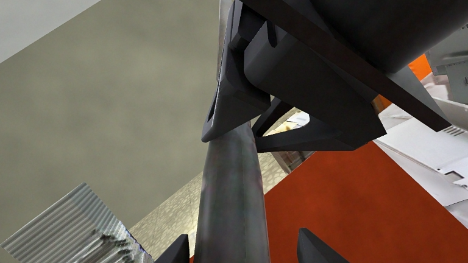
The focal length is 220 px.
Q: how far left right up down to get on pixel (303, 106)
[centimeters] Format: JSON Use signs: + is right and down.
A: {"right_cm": 2.3, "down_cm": -5.8}
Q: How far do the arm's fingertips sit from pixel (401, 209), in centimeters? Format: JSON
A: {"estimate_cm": 19.4}
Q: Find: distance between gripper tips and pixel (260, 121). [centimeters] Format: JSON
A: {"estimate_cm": 8.5}
